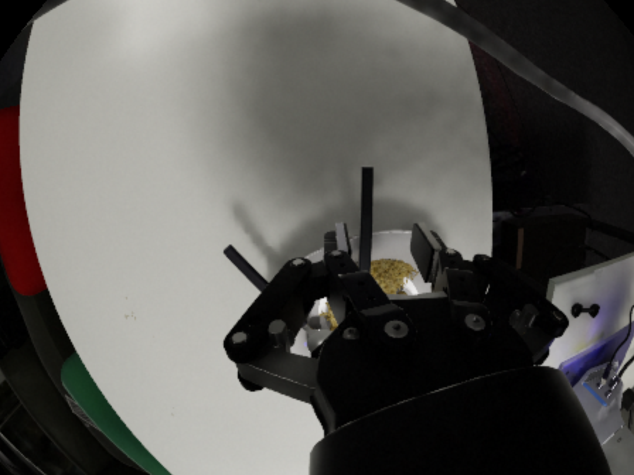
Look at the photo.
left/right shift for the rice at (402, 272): 4.7 centimetres right
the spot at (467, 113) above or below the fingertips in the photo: above
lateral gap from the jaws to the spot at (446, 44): 9.8 centimetres right
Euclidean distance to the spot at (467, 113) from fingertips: 19.7 centimetres
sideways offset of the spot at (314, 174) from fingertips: 4.6 centimetres left
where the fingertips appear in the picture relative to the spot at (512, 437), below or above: above
